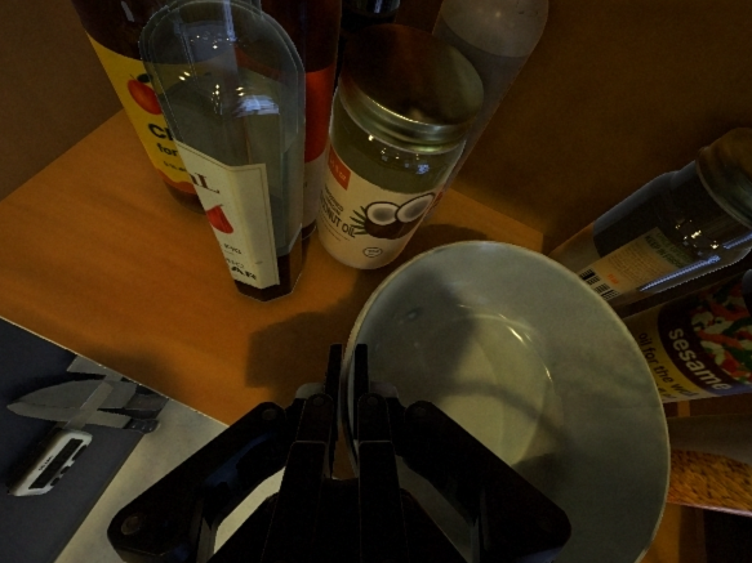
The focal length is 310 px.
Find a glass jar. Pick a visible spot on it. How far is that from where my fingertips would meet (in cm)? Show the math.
Where the fingertips would meet: at (349, 359), depth ≈ 17.0 cm
Glass jar: at (650, 251), depth ≈ 20.6 cm
Forward = object depth − fingertip depth = 20.6 − 17.0 = 3.6 cm
Right of the fingertips ≈ 19.6 cm
Down from the fingertips ≈ -6.4 cm
Distance = √(forward² + right² + down²) = √(3.6² + 19.6² + (-6.4)²) = 20.9 cm
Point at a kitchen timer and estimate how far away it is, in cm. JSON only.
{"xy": [59, 451], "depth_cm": 39.9}
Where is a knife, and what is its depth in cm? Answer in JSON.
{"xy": [137, 423], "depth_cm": 57.0}
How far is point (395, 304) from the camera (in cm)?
20.9
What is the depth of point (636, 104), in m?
0.208
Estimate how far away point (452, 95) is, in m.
0.147
